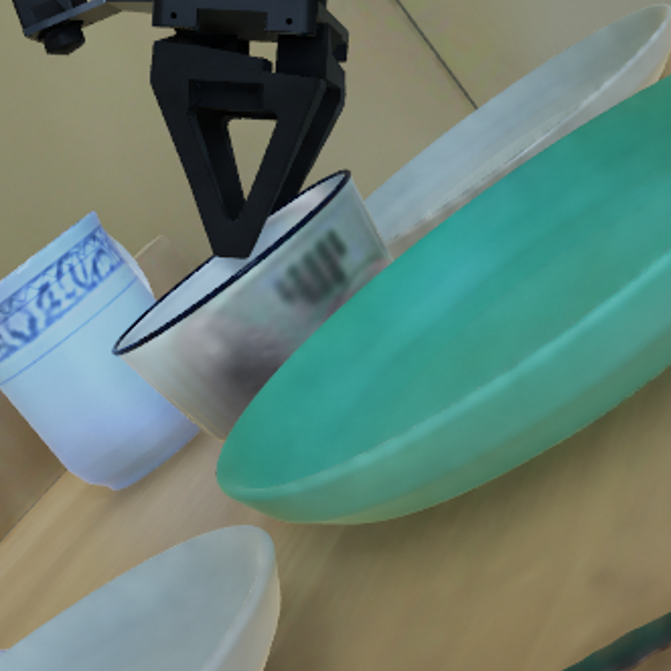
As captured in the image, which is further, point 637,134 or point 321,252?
point 321,252

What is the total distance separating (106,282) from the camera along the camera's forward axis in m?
0.591

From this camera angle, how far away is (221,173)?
0.596 metres

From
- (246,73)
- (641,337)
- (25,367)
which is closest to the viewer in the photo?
(641,337)

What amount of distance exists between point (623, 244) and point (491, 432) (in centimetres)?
13.0

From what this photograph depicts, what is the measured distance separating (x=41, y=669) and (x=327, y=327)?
139 mm

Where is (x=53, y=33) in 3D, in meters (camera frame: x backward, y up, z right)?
(-0.572, 0.127, -0.119)

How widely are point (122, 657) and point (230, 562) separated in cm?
5.3

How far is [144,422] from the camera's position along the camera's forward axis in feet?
1.936

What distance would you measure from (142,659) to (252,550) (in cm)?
6.2

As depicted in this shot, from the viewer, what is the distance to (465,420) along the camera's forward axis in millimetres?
287

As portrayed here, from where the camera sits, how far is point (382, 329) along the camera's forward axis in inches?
17.91

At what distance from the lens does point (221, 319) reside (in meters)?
0.472

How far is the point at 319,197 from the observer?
554 millimetres

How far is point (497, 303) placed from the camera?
0.435 meters

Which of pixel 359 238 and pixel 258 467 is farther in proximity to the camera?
pixel 359 238

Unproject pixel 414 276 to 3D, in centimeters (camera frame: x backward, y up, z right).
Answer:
(-46.4, 2.0, 2.7)

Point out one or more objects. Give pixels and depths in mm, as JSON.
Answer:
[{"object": "green plate", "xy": [477, 335], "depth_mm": 419}]
